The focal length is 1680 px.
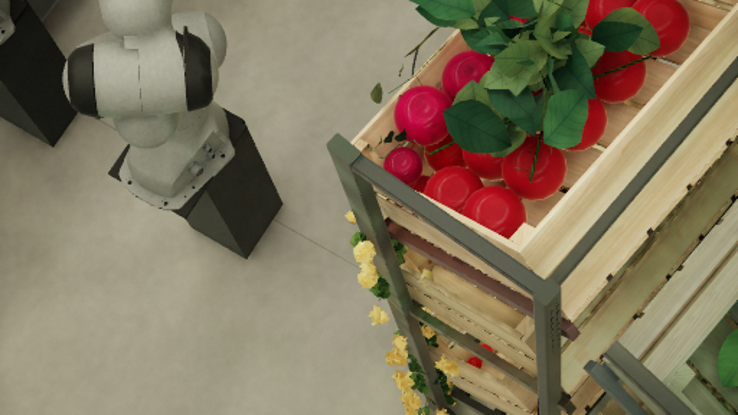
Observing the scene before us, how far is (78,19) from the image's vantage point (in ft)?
12.062

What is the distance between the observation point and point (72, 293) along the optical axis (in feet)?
11.383

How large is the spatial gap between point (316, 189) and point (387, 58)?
1.071 ft

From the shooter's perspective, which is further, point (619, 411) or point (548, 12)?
point (619, 411)

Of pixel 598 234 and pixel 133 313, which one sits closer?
pixel 598 234

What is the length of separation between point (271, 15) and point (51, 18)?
1.610 ft

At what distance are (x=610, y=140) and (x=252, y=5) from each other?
5.422ft

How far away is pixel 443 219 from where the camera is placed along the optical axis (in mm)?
1888

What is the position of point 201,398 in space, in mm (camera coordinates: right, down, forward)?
(-337, 383, 3367)

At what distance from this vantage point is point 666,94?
193.8cm

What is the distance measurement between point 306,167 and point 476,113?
1.497 meters

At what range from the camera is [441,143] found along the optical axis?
7.232 feet

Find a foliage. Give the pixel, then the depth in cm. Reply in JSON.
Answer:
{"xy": [539, 52], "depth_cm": 200.8}

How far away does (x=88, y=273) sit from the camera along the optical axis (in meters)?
3.480

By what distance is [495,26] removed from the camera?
6.602ft

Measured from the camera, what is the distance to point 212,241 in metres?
3.474

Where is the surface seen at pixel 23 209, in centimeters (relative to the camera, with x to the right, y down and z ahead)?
(-72.9, 0.5, 354.2)

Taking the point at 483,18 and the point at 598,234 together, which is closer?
the point at 598,234
